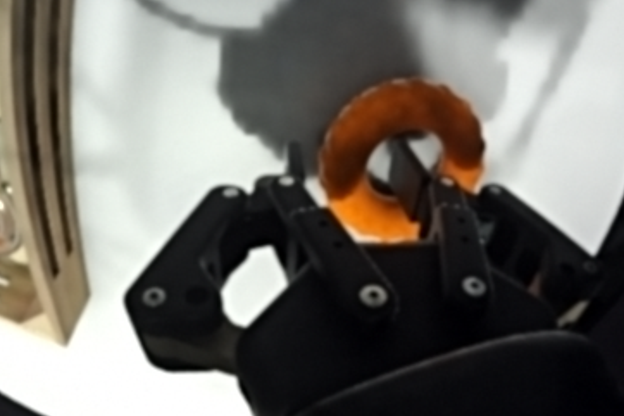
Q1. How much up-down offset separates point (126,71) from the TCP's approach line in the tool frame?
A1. That's 39 mm up, gripper frame.

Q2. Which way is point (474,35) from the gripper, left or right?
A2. Going by the photo, right.

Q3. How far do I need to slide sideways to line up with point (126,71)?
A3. Looks like 106 mm to the left.

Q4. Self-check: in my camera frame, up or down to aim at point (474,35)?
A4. Move the hand up.

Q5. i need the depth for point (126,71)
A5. It's roughly 165 mm from the lens.

